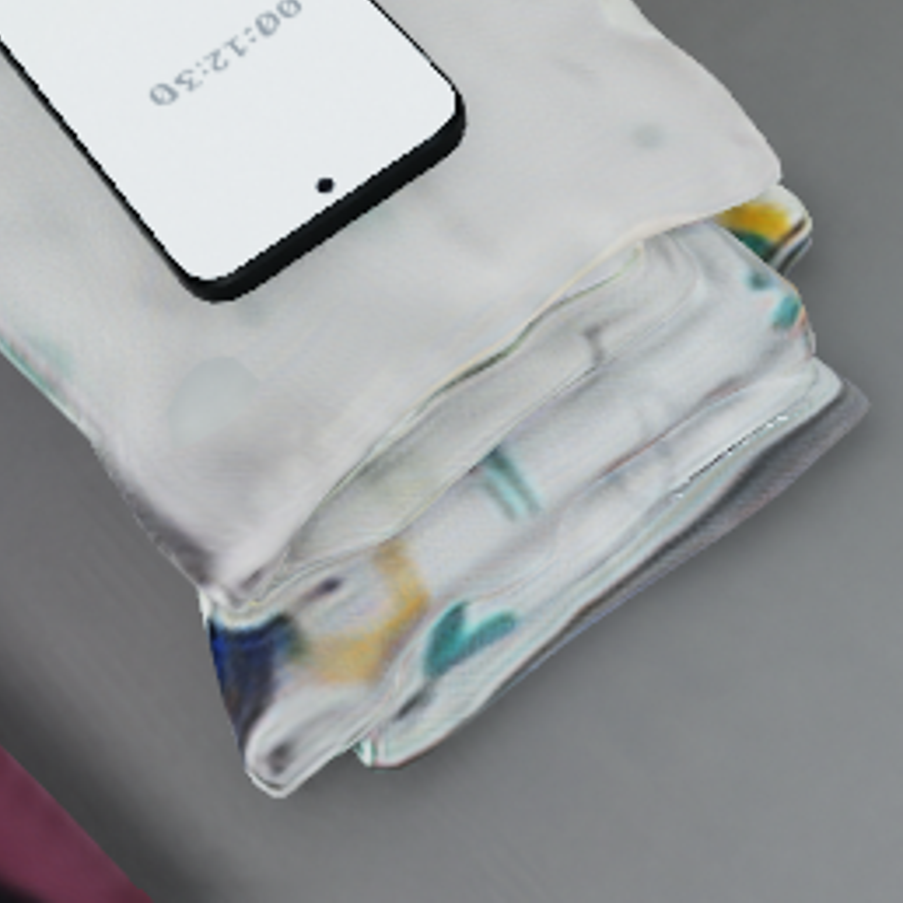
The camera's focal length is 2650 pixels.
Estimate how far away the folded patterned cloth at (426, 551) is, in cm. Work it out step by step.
Physical span ≈ 14.3 cm
Endpoints: (224, 706), (783, 278)
Span in the image = sqrt((783 - 224)^2 + (706 - 278)^2) = 704 px
Depth = focal length * physical span / span in the image = 2650 * 14.3 / 704 = 53.8 cm
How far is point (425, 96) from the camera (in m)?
0.548
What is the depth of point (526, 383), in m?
0.538
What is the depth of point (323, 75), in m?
0.560
